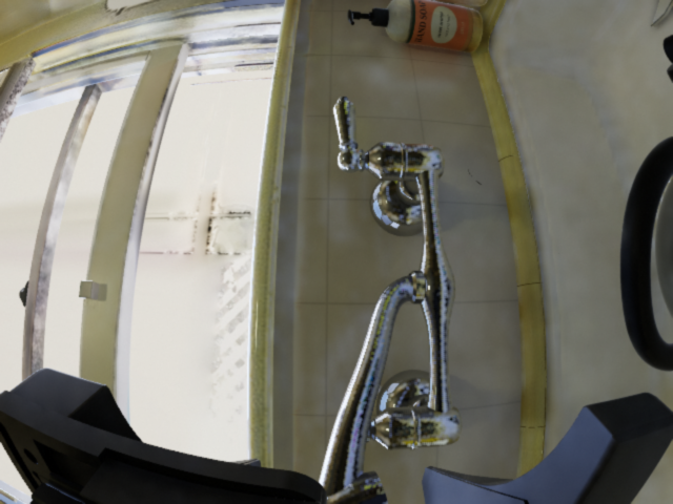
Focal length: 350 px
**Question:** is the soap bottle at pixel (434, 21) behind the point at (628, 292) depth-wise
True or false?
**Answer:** true

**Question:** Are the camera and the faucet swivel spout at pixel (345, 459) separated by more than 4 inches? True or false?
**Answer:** true

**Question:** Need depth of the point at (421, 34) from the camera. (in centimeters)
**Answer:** Roughly 38.5 centimeters.

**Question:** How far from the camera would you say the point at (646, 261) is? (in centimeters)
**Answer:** The point at (646, 261) sits about 12.2 centimeters away.

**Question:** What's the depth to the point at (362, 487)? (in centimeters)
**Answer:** 13.8 centimeters.

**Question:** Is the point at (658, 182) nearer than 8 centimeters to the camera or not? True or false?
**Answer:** false

